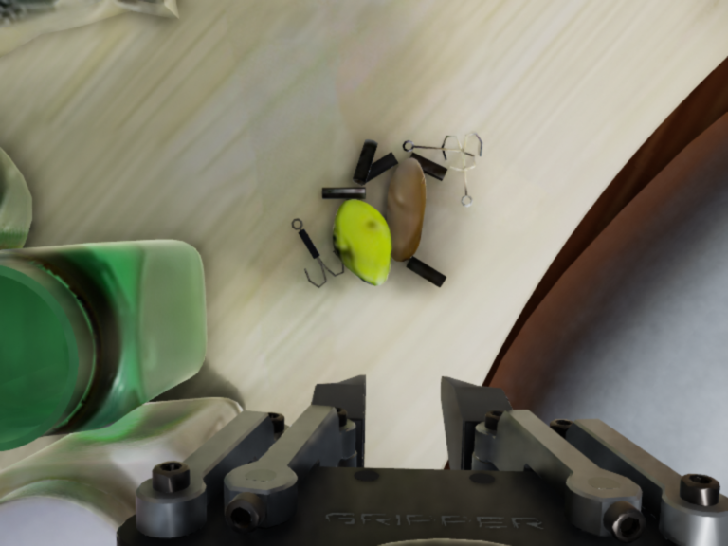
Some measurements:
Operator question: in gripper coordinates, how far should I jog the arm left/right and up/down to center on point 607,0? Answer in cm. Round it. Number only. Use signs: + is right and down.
[8, -12]
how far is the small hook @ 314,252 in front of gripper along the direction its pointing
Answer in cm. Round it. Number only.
7
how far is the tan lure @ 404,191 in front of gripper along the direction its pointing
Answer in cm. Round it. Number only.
7
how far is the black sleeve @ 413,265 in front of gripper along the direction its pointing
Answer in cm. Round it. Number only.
7
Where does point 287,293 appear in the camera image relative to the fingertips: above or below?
above
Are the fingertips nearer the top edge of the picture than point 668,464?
yes
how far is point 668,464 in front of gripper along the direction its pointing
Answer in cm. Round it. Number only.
7
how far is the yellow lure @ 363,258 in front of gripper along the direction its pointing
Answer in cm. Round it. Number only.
6
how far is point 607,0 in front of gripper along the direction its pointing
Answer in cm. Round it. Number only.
8
